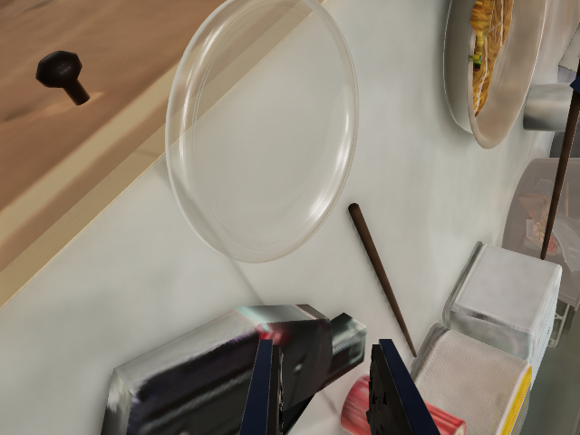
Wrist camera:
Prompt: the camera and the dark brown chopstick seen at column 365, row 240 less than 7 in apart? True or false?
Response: false

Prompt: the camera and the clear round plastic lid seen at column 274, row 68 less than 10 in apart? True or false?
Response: true

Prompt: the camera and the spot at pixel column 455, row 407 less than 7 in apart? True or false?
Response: false

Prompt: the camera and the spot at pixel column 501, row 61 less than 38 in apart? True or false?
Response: true

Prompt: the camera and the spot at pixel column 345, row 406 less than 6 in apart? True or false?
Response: false

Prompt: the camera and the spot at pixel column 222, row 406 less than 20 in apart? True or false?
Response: true

